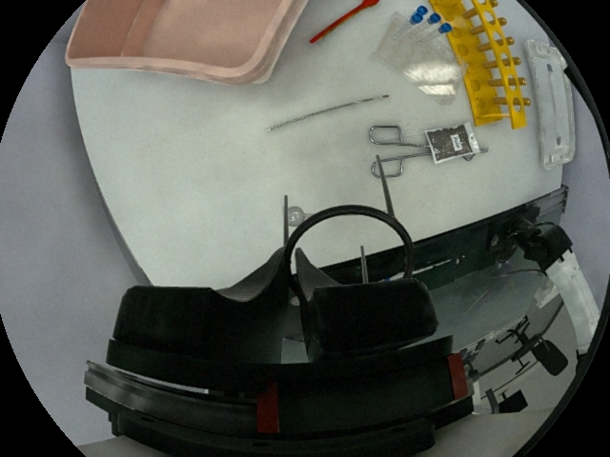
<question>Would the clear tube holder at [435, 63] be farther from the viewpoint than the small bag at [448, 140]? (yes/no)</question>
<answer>no</answer>
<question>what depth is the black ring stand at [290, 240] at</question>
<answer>12.2 cm</answer>
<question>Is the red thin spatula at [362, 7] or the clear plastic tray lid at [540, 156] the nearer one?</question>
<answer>the red thin spatula</answer>
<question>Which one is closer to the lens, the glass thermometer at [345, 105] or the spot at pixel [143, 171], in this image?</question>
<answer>the glass thermometer at [345, 105]</answer>
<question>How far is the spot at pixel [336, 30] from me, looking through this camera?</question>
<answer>21.2 cm</answer>
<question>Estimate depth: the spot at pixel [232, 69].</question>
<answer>12.6 cm</answer>
